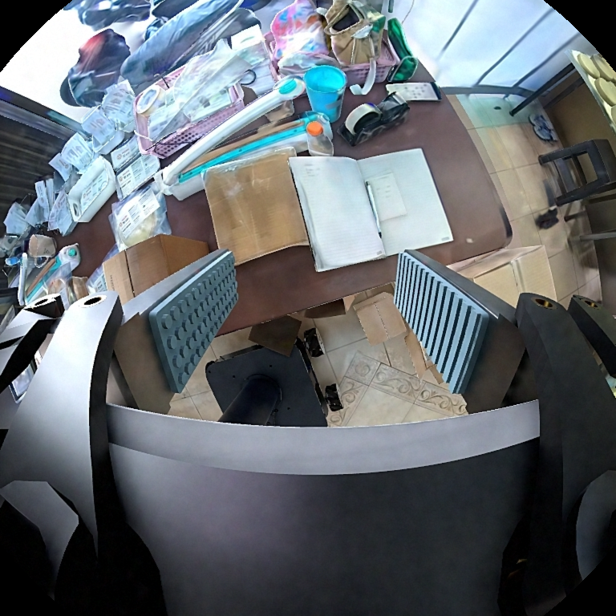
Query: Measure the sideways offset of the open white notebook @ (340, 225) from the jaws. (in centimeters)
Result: right: 5.4
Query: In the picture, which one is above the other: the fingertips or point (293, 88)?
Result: point (293, 88)
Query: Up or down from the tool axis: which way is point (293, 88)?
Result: up
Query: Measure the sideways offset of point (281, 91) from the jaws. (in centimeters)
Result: left: 5.6
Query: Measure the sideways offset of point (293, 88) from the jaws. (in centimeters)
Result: left: 3.5
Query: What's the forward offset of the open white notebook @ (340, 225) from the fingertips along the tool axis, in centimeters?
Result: 43.3
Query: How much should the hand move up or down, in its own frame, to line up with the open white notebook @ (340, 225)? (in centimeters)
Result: down: 2.8
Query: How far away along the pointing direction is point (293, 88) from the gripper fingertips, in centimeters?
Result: 36.8
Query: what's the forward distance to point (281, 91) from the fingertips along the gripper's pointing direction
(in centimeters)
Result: 37.5
